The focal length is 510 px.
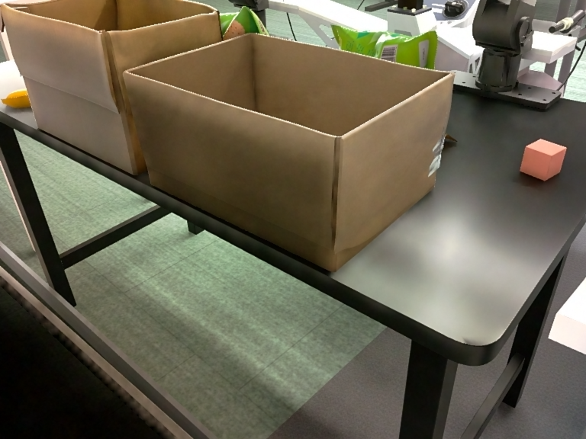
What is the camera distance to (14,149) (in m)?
1.160

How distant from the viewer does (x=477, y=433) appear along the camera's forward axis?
891mm

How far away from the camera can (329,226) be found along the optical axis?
0.469m

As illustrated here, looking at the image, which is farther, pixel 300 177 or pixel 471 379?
pixel 471 379

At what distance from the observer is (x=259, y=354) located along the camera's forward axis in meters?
1.266

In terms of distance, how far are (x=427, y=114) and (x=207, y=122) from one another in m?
0.225

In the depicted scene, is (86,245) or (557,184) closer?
(557,184)

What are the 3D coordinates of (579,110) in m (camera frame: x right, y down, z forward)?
(0.455, -0.173, 0.816)

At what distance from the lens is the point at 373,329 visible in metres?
1.321

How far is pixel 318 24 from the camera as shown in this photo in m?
1.202

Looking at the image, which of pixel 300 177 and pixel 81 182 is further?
pixel 81 182

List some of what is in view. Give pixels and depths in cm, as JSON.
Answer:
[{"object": "brown cardboard box", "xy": [297, 161], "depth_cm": 45.9}, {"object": "salmon block", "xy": [544, 165], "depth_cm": 62.7}]

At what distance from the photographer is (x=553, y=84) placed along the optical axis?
129.9 centimetres

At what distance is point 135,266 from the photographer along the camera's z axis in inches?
62.05

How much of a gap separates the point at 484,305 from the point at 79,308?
4.086 ft

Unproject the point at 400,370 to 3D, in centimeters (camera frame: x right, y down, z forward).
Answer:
(25.1, 35.5, 120.3)

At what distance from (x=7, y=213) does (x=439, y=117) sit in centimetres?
177.7

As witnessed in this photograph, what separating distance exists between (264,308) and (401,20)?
79.7cm
